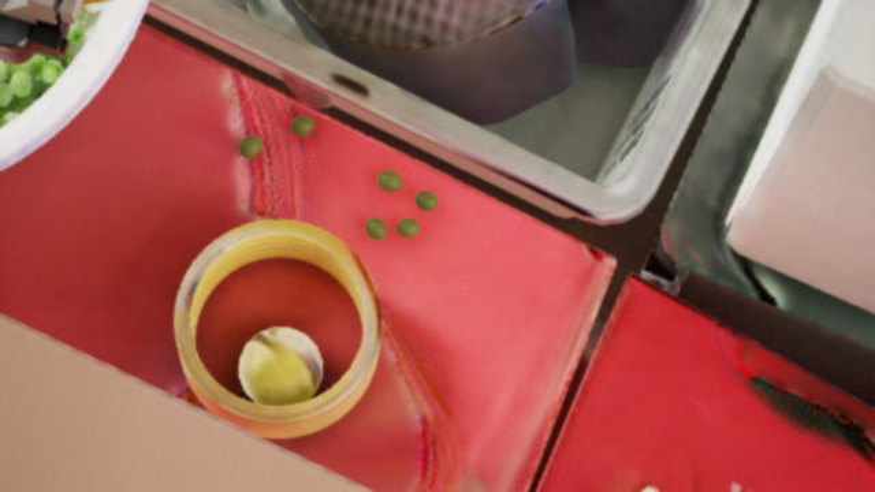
Q: Would you mind estimating how wide the yellow tape roll at column 335, row 405 is (metres)? No need to be exact.
A: 0.1
Q: Estimate the distance from the camera to the yellow tape roll at column 335, row 405. I need it in metres. No need to be exact.
A: 1.4
